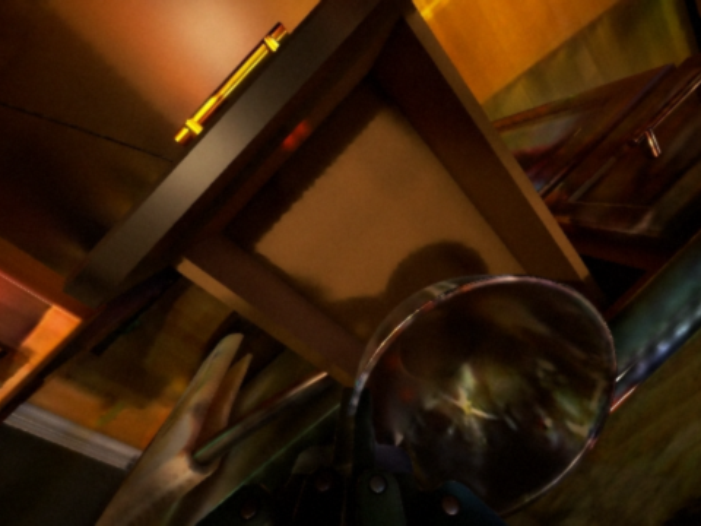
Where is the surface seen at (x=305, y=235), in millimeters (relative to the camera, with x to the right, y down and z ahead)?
(-42, -29, 288)

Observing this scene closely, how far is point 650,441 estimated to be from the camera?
0.17m

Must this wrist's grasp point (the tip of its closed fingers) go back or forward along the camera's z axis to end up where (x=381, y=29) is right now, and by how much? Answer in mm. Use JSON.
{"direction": "forward", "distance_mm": 46}

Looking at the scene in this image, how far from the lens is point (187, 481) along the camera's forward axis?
35.2cm

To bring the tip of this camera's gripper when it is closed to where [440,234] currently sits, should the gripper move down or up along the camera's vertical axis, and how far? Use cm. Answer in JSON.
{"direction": "up", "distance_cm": 9.7}

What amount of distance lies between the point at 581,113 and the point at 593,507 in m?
0.53

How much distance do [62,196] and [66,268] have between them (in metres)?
0.22

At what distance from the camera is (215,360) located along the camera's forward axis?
540mm

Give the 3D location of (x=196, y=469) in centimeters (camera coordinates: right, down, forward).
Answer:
(-18.4, 25.3, 35.3)

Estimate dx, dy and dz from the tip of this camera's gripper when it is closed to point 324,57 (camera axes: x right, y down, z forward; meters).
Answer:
(-0.016, -0.168, 0.017)

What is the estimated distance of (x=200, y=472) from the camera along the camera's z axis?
1.161 ft

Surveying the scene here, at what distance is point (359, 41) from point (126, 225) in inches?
6.68

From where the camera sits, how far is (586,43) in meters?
0.97

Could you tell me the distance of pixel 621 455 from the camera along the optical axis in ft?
0.56

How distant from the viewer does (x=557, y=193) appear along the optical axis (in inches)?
12.96

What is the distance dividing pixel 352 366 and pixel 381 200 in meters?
0.17

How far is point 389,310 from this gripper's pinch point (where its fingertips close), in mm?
207

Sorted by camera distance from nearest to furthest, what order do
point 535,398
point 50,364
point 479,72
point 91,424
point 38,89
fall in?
point 535,398 → point 50,364 → point 38,89 → point 479,72 → point 91,424

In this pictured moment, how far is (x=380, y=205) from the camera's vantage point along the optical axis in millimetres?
290

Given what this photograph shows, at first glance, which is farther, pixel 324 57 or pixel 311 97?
pixel 311 97

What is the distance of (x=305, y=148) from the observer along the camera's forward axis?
266 millimetres

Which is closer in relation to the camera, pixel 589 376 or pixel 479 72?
pixel 589 376

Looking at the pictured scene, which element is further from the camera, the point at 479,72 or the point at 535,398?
the point at 479,72

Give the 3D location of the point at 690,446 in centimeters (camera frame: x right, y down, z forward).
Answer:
(25.0, 13.3, 18.2)

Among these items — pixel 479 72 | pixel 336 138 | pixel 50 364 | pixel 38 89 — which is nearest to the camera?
pixel 336 138

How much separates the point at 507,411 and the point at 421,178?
22.2 centimetres

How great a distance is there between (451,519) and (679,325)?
198mm
